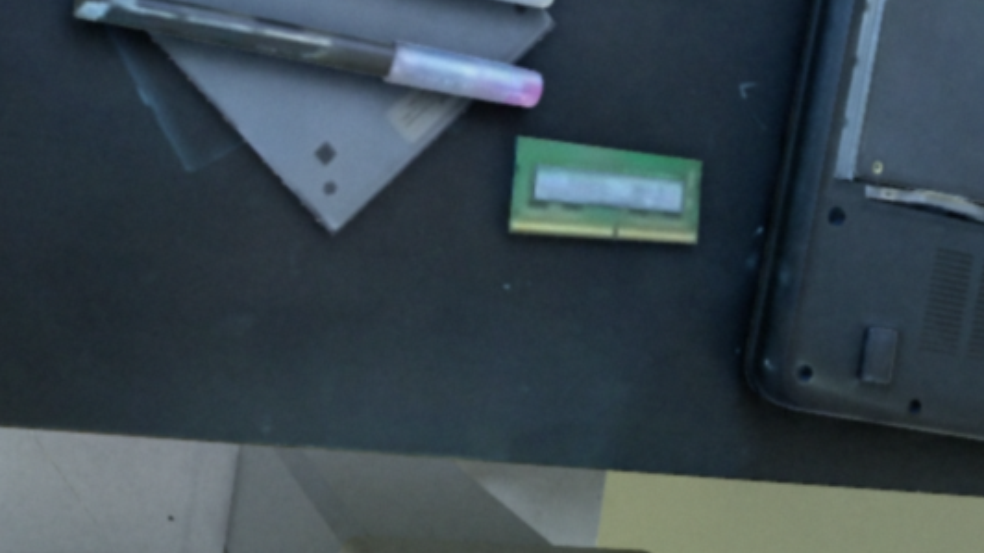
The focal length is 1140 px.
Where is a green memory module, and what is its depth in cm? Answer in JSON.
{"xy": [607, 187], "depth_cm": 38.0}
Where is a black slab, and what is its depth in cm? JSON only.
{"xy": [975, 97], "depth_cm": 40.1}
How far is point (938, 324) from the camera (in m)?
0.40
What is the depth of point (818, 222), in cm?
38.2
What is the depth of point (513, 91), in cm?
36.0
